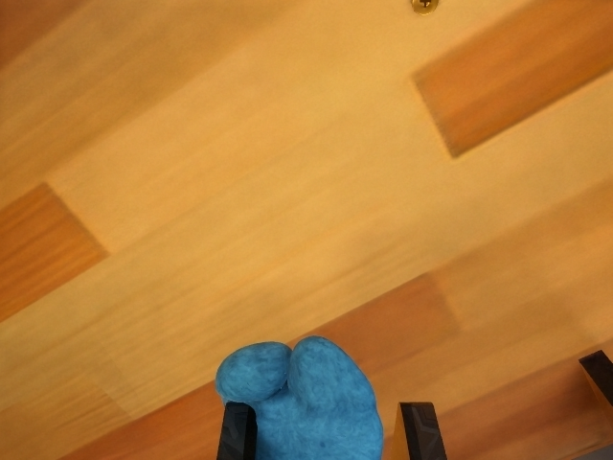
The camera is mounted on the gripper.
sensor-to-blue doll @ (x=290, y=385) distance	97 mm
depth to the point at (x=232, y=371)	97 mm
less depth (the point at (x=494, y=68) vs the point at (x=602, y=243))	the point at (x=494, y=68)
closer one (the point at (x=238, y=304), the point at (x=445, y=9))	the point at (x=445, y=9)
estimated 3D distance, the blue doll @ (x=290, y=385) to the point at (x=555, y=261)	114 mm
the point at (x=555, y=261) depth from viewpoint	170 mm
